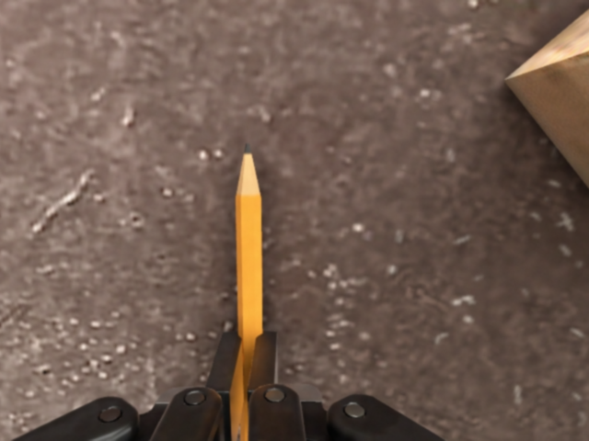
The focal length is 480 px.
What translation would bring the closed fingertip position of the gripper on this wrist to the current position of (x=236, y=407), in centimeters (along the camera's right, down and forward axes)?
(-0.2, 0.6, -2.5)

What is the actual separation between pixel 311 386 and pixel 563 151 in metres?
0.106

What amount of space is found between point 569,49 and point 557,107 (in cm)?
2.0

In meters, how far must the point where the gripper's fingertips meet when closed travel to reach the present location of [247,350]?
0.009

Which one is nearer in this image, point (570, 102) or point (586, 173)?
point (570, 102)

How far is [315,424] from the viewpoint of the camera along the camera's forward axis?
0.112m

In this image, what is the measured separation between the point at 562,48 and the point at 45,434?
0.152 m

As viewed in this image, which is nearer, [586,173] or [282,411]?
[282,411]

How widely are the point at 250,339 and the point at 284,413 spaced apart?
48 mm

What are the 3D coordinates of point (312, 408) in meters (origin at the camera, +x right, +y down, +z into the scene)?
(0.004, 0.046, 0.118)

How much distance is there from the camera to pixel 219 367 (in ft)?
0.437

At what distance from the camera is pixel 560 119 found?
13.7cm

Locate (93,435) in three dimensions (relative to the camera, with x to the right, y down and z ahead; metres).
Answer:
(-0.042, 0.045, 0.099)

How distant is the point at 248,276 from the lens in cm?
14.7

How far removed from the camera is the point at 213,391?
0.374ft

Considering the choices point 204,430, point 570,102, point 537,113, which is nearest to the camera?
point 204,430

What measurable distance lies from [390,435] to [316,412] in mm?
23

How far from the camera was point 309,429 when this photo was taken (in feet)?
0.361

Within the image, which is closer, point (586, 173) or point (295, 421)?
point (295, 421)

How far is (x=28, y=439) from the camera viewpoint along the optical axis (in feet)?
0.316

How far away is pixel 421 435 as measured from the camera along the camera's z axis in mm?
99

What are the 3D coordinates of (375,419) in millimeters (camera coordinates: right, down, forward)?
(18, 43, 104)

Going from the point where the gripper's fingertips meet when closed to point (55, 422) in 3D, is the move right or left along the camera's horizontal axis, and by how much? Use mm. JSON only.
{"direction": "left", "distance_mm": 37}

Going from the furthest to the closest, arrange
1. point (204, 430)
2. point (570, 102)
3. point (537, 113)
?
point (537, 113), point (570, 102), point (204, 430)

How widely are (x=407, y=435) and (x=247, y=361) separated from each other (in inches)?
2.59

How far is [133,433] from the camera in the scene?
104 mm
